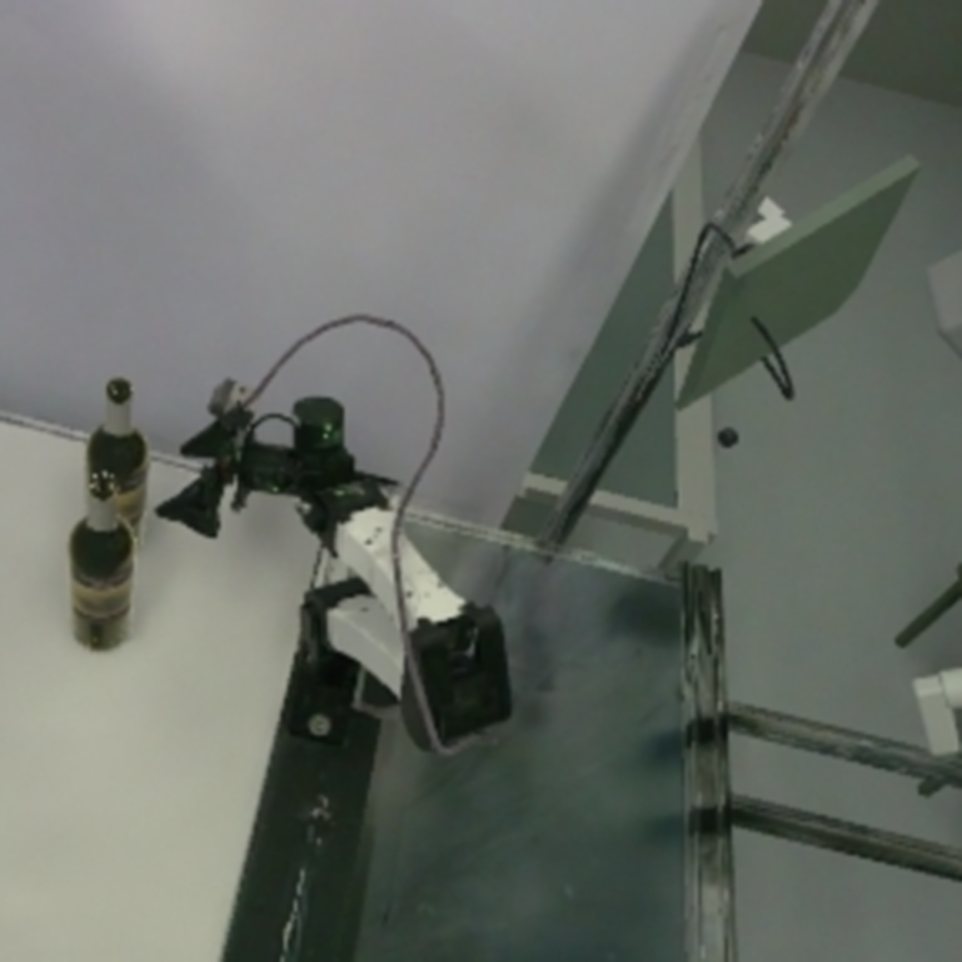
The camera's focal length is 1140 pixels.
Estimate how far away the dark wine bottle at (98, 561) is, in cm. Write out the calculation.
True size ≈ 7.4 cm
Endpoints: (67, 561), (136, 561)
Apparent size = 136 - 67 = 69 px
Distance = focal length · true size / apparent size = 1140 · 7.4 / 69 = 122.3 cm
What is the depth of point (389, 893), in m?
1.264
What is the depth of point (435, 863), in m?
1.293
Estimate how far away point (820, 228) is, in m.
1.011
